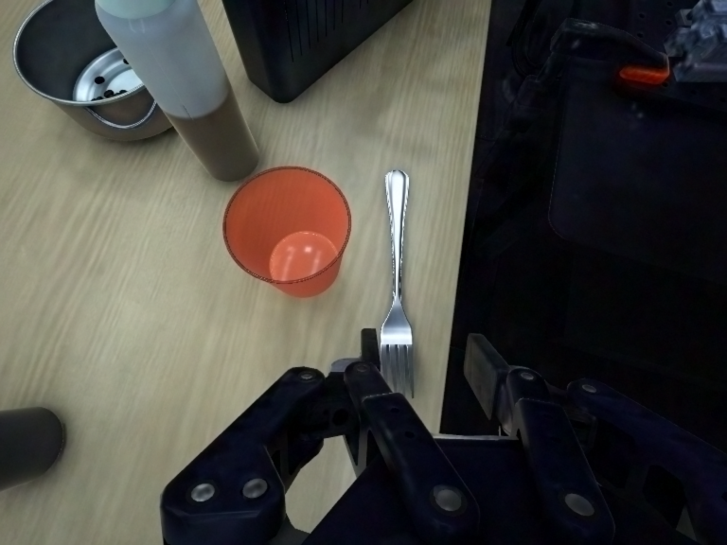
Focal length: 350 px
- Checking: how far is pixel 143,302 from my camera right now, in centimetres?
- 27 centimetres.
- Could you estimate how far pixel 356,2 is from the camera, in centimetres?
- 30 centimetres.
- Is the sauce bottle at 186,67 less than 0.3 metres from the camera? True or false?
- True.
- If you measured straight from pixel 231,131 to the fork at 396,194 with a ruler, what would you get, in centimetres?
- 14 centimetres.
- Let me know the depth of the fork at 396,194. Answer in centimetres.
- 30 centimetres.
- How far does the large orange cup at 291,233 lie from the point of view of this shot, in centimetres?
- 29 centimetres.
